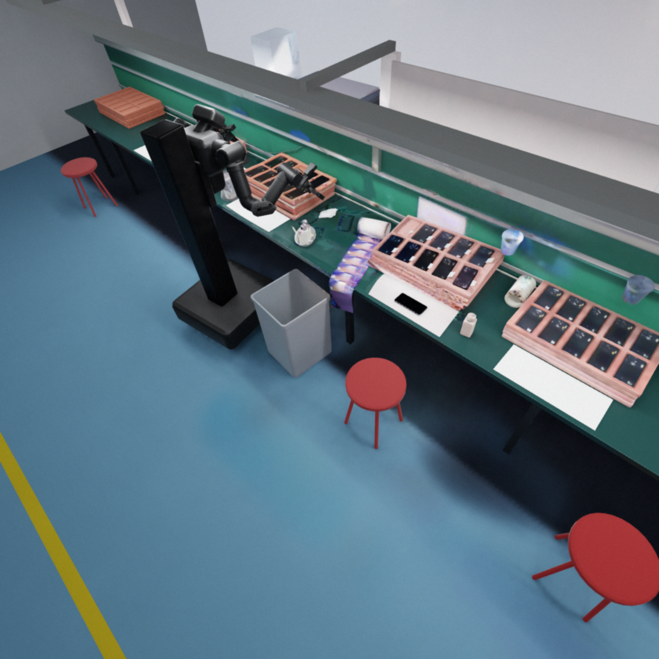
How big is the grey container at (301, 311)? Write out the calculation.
Physical size ≈ 62.8 cm
Opposite edges: (273, 281), (321, 359)
Size in the image = √((321 - 273)² + (359 - 281)²) = 92 px
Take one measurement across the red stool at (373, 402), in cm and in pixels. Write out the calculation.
Physical size ≈ 28.4 cm
Opposite edges: (350, 402), (399, 403)
Size in the image = √((399 - 350)² + (403 - 402)²) = 49 px
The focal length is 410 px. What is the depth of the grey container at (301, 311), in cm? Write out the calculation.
Distance = focal length × physical size / size in the image = 410 × 62.8 / 92 = 279.9 cm
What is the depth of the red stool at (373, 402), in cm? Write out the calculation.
Distance = focal length × physical size / size in the image = 410 × 28.4 / 49 = 237.6 cm
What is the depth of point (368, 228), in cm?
242.1
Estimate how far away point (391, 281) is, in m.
2.223
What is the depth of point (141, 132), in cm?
200.6
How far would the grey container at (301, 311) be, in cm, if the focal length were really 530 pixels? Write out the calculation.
Distance = focal length × physical size / size in the image = 530 × 62.8 / 92 = 361.8 cm
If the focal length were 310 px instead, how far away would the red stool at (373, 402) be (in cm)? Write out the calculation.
Distance = focal length × physical size / size in the image = 310 × 28.4 / 49 = 179.7 cm
